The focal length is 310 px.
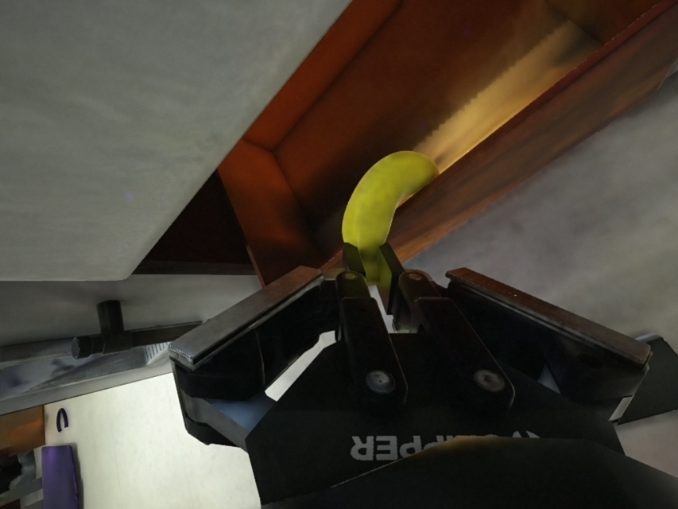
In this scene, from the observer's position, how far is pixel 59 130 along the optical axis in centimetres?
10.4

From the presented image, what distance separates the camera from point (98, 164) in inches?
4.77

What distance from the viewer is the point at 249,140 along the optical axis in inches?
15.44

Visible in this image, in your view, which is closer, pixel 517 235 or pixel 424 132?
pixel 424 132

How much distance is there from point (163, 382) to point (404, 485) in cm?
110.4

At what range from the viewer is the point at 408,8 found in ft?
1.075

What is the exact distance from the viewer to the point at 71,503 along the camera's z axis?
1205 millimetres

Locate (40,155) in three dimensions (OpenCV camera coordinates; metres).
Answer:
(-0.108, -0.036, 0.108)

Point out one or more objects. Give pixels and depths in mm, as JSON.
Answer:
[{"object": "yellow toy banana", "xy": [390, 184], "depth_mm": 169}, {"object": "purple flat panel", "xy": [56, 491], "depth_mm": 1307}]

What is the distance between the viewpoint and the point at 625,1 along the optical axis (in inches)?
7.70

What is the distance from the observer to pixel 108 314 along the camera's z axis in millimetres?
220

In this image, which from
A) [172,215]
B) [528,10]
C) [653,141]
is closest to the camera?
[172,215]

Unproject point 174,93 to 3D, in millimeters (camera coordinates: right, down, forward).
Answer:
(-60, -59, 111)

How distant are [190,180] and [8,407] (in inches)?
15.66

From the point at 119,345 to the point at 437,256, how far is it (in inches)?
16.82

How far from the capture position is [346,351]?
9.0 cm

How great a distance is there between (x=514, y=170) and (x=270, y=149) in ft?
0.995

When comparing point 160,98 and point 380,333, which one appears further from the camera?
point 160,98
